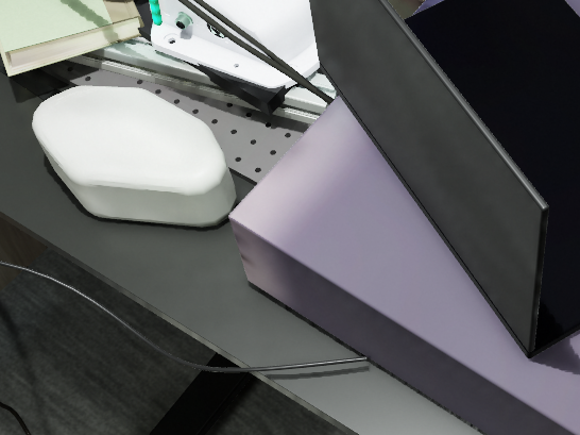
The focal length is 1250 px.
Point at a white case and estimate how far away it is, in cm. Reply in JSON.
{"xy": [187, 173], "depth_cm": 117.0}
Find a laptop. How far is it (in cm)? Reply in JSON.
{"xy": [552, 103], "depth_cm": 114.0}
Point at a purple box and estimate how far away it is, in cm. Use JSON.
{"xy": [377, 255], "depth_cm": 106.8}
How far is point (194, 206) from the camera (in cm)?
119.6
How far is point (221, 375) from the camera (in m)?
2.132
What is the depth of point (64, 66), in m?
1.344
